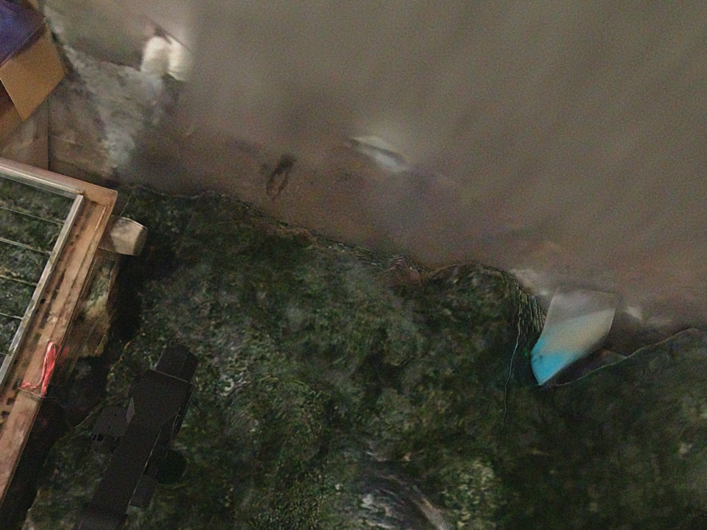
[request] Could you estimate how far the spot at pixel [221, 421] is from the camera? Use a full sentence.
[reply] From the lens, the spot at pixel [221, 421] is about 122 centimetres away.
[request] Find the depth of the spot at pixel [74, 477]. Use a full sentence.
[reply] The picture puts the spot at pixel [74, 477] at a depth of 104 centimetres.
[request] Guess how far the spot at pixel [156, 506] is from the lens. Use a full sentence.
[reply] The distance between the lens and the spot at pixel [156, 506] is 105 centimetres.
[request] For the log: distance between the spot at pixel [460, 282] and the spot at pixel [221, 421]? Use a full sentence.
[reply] The distance separating the spot at pixel [460, 282] and the spot at pixel [221, 421] is roughly 66 centimetres.
